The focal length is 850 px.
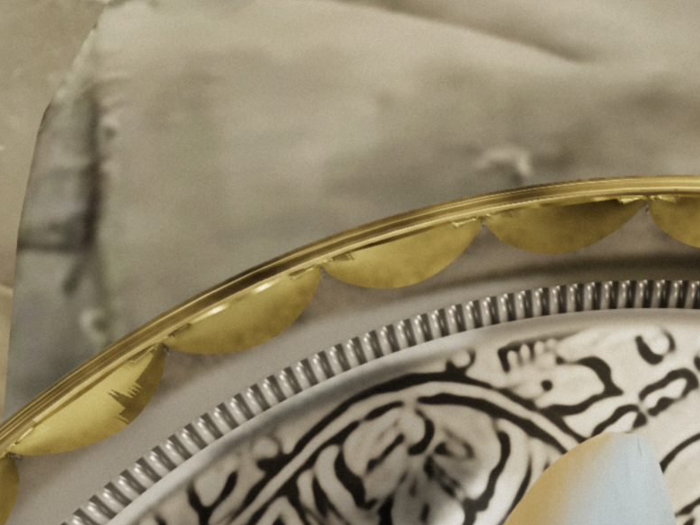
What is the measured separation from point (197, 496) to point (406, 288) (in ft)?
0.162

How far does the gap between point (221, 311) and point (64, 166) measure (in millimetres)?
57

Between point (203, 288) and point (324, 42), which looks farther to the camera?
point (324, 42)

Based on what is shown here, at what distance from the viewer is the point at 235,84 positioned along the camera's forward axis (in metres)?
0.177

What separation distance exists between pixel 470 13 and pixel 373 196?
0.054 meters

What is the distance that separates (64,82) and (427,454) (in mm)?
106

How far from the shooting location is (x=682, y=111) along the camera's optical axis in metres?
0.174

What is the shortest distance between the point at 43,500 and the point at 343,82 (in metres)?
0.097

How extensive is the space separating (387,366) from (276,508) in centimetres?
3.0

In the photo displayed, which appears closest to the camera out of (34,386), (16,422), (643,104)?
(16,422)

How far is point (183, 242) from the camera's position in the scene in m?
0.159

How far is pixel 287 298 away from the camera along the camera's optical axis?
134mm

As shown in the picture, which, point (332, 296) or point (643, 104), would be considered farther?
point (643, 104)

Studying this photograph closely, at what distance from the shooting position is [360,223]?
6.32 inches

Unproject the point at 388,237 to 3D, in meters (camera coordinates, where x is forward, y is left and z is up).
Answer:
(0.132, -0.006, 0.004)

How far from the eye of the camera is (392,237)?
132 mm

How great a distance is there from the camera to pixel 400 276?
0.137m

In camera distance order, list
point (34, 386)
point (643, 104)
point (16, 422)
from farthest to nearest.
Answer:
point (643, 104) > point (34, 386) > point (16, 422)

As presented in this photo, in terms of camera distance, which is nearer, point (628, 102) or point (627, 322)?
point (627, 322)

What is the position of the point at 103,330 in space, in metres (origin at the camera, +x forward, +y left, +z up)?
(0.155, 0.043, -0.012)

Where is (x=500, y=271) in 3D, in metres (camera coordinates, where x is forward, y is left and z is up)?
(0.143, -0.026, -0.001)

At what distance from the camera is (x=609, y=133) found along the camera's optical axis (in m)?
0.171

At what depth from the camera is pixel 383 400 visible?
14.6 cm
